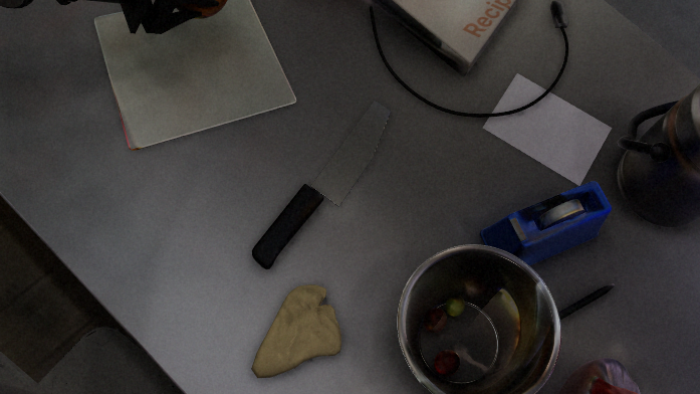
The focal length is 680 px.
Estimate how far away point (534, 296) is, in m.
0.763
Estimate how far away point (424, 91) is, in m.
0.940
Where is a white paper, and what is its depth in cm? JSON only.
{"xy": [550, 143], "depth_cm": 93.5}
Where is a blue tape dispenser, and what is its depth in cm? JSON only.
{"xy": [575, 226], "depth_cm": 80.9}
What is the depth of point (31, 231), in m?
1.608
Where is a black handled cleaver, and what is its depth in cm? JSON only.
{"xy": [346, 156], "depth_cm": 88.9}
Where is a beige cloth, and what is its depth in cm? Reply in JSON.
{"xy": [288, 349], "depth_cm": 78.3}
